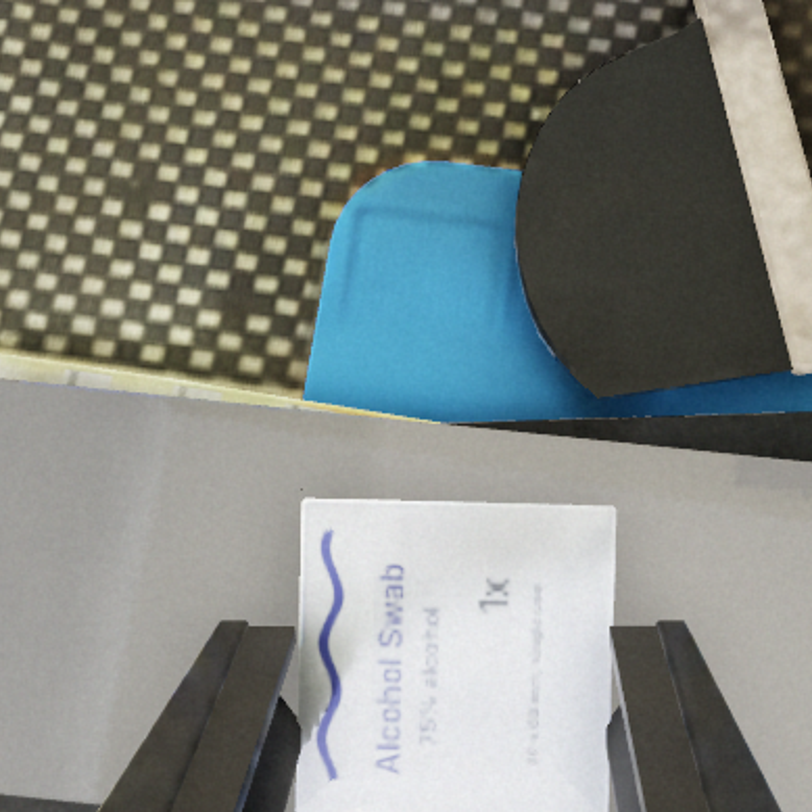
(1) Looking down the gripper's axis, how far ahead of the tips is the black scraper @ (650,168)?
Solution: 6.9 cm or so.
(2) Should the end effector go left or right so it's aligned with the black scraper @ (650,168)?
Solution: Easy: right.
